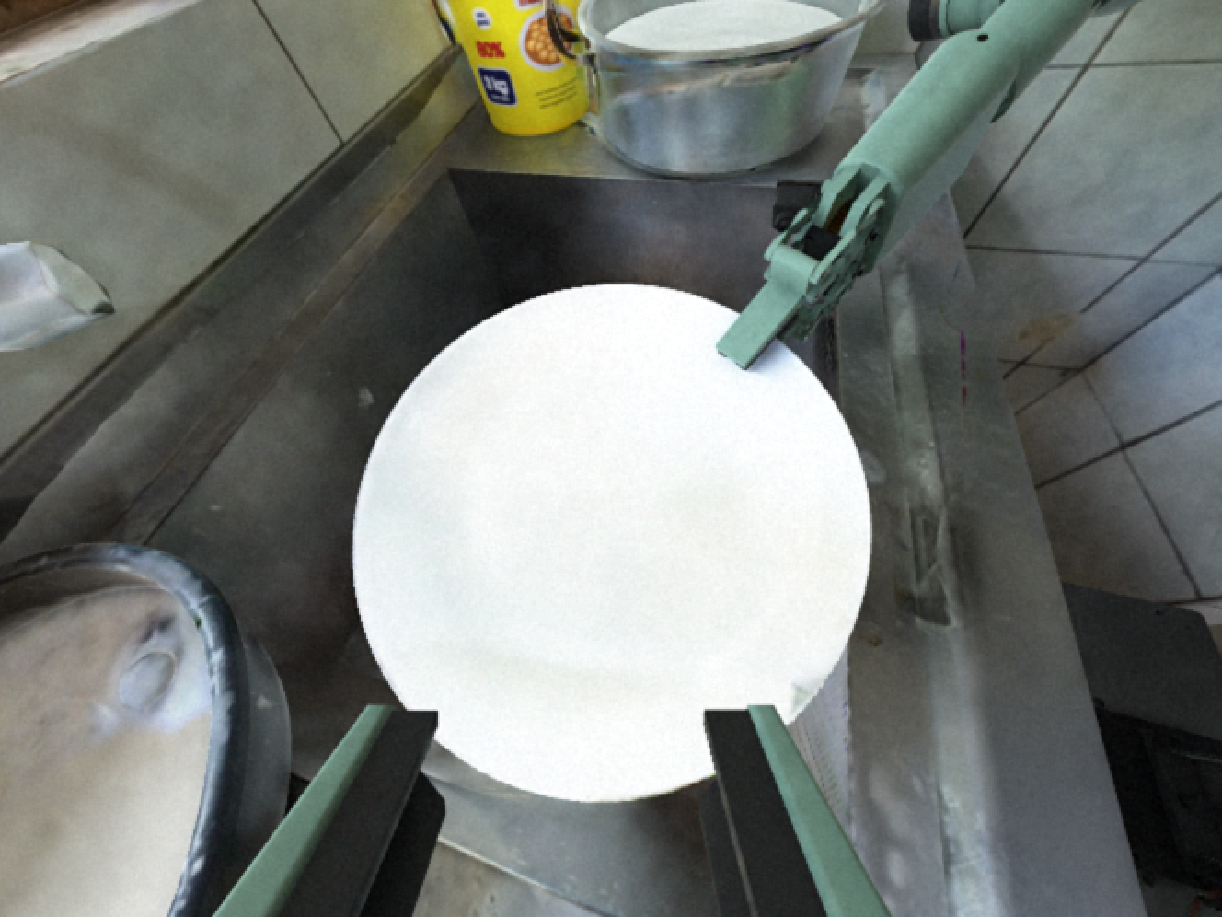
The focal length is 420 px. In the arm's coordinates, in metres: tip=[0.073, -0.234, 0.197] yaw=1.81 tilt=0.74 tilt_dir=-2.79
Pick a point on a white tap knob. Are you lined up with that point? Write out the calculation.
White tap knob: at (19, 293)
Where the gripper would land if lowered straight down: (620, 699)
Gap right in the image ~ -0.259 m
Gap up in the image ~ 0.155 m
Image right, in the arm's axes = (cos(yaw), sin(yaw)) = (cos(1.81), sin(1.81)) = (-0.237, 0.972)
Image up, in the arm's axes = (-sin(yaw), cos(yaw)) = (-0.972, -0.237)
Move = gap right * image right + gap up * image up = -0.259 * (-0.237, 0.972) + 0.155 * (-0.972, -0.237) = (-0.089, -0.288) m
Goal = tip + move = (0.073, -0.234) + (-0.089, -0.288) = (-0.016, -0.522) m
Length of the move = sqrt((-0.089)**2 + (-0.288)**2) = 0.301 m
Lined up (within 0.02 m)? 0.301 >= 0.02, so no
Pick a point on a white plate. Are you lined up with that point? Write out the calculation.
White plate: at (556, 437)
Where the gripper would land if lowered straight down: (620, 699)
Gap right in the image ~ -0.036 m
Gap up in the image ~ 0.131 m
Image right, in the arm's axes = (cos(yaw), sin(yaw)) = (cos(1.81), sin(1.81)) = (-0.237, 0.972)
Image up, in the arm's axes = (-sin(yaw), cos(yaw)) = (-0.972, -0.237)
Move = gap right * image right + gap up * image up = -0.036 * (-0.237, 0.972) + 0.131 * (-0.972, -0.237) = (-0.119, -0.066) m
Goal = tip + move = (0.073, -0.234) + (-0.119, -0.066) = (-0.046, -0.300) m
Length of the move = sqrt((-0.119)**2 + (-0.066)**2) = 0.136 m
Lined up (within 0.02 m)? 0.136 >= 0.02, so no
